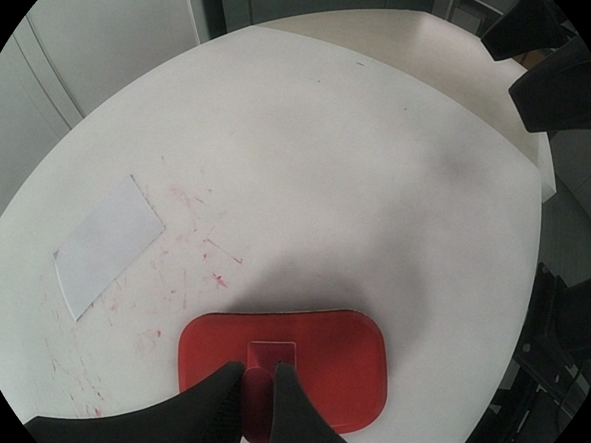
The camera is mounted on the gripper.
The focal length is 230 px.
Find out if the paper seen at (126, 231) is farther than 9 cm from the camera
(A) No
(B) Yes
(B)
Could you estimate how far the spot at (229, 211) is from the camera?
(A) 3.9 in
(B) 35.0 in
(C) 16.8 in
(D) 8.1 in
(D)
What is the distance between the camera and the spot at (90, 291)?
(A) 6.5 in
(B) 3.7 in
(A)
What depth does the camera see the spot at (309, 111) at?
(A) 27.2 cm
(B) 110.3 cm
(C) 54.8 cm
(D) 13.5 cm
(A)
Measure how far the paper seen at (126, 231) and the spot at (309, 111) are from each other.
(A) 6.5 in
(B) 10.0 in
(B)
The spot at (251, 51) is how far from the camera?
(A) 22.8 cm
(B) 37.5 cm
(B)
